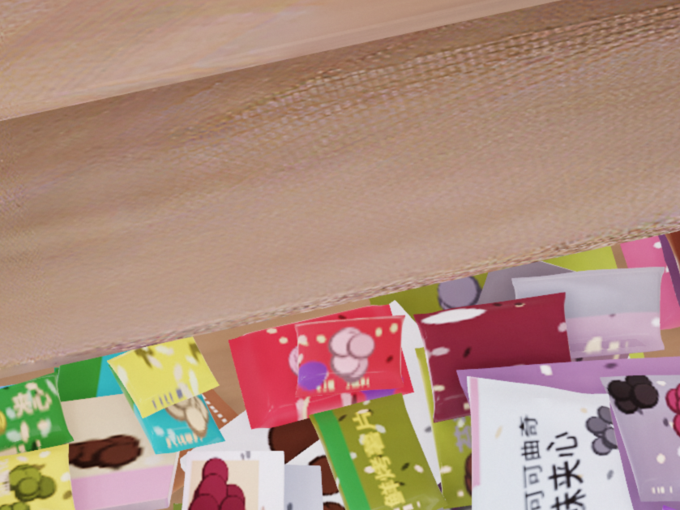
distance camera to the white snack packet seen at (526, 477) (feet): 7.7
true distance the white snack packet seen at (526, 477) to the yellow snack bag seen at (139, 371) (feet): 0.9
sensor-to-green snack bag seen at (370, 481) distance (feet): 7.9
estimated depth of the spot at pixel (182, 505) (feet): 7.8
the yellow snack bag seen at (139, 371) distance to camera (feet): 7.7
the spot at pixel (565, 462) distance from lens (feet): 7.6
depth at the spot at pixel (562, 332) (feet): 8.1
